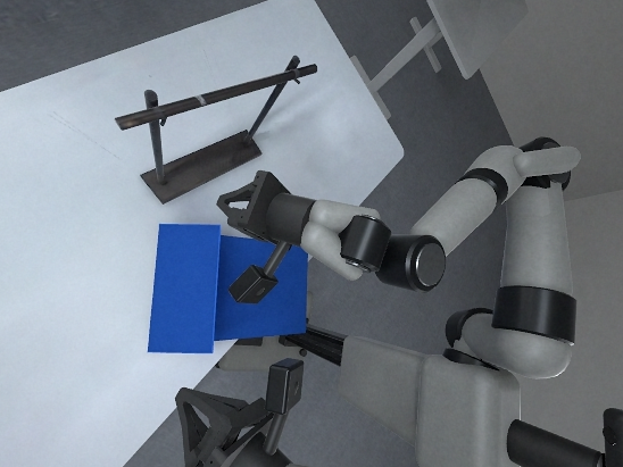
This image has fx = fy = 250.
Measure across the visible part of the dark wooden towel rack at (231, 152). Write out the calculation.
Actual size ≈ 34.8 cm
Edges: (152, 148), (317, 66)
Size in the image = √((317 - 152)² + (148 - 66)²) = 184 px
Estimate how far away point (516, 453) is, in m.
0.357
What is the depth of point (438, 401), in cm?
42.1
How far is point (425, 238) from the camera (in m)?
0.264
